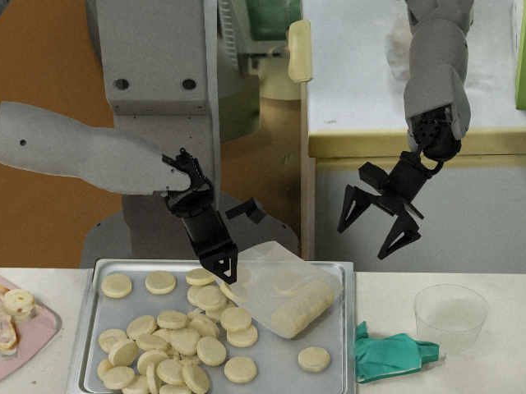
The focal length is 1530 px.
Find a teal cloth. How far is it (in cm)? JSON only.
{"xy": [393, 348], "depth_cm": 255.5}
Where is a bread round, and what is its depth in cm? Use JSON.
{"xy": [248, 334], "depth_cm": 261.1}
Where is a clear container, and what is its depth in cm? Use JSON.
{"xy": [448, 313], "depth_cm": 264.5}
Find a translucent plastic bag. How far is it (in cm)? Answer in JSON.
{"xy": [273, 300], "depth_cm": 260.8}
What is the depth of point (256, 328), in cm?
264.0
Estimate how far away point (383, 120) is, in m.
3.057
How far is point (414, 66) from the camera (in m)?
2.688
